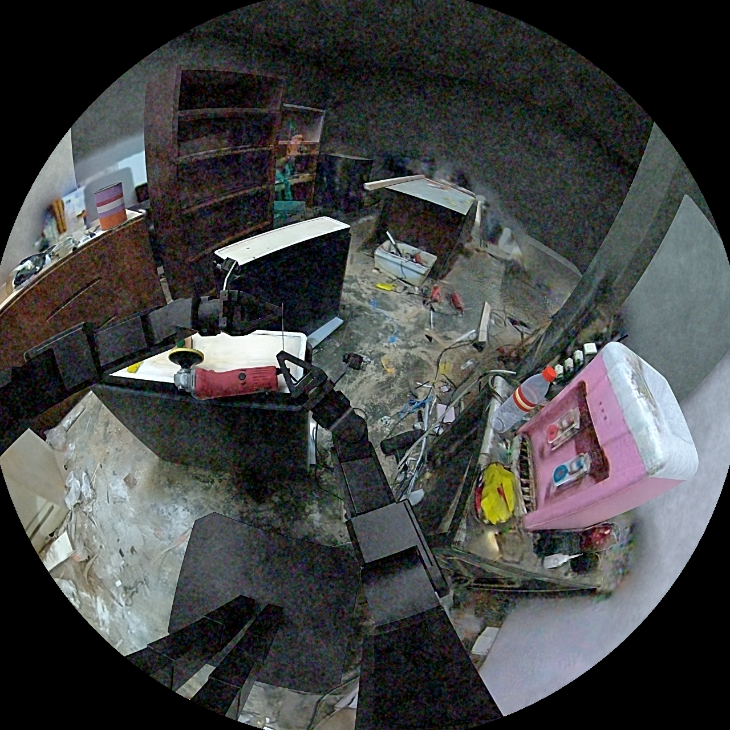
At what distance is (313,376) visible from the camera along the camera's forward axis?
16.36 inches

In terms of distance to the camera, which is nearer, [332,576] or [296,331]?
[332,576]

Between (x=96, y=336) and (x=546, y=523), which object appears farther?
(x=546, y=523)

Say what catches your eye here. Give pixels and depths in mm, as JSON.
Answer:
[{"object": "yellow bag", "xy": [490, 491], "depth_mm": 458}, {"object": "dark red glass jar", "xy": [604, 532], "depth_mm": 349}, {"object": "pink drink dispenser", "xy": [637, 445], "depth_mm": 220}]

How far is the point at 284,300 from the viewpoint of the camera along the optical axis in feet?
4.130

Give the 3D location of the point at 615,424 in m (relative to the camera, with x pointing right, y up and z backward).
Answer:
(0.403, -0.095, -0.273)

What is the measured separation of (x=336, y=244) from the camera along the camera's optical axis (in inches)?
52.61

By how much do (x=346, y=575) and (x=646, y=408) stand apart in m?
0.919

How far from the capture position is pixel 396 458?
4.043 feet

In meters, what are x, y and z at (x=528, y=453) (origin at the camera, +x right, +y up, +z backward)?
(0.412, -0.223, -0.539)

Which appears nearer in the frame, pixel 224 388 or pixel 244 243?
pixel 224 388

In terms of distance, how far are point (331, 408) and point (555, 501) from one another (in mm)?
509

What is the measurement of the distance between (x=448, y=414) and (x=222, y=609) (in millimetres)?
1422

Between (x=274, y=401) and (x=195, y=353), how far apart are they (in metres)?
0.230

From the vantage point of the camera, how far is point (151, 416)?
0.631m

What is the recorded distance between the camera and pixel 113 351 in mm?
288

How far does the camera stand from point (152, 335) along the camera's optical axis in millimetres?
340

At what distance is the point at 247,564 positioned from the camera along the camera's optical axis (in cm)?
62.5
